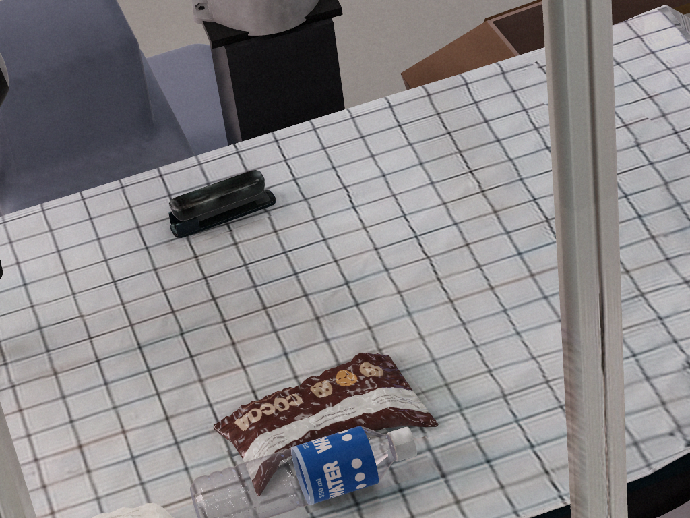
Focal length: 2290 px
Seen from the camera, pixel <671, 227> lies at a depth of two hundred fifty-three centimetres.
A string stretched from the black stapler @ <239, 198> to pixel <182, 398> would measure twenty-nine centimetres.
Depth comparison of the clear plastic bottle @ <269, 488> and pixel <139, 204>: the farther is pixel <139, 204>.
From the lens, the black stapler @ <239, 198> is about two hundred sixty centimetres away.
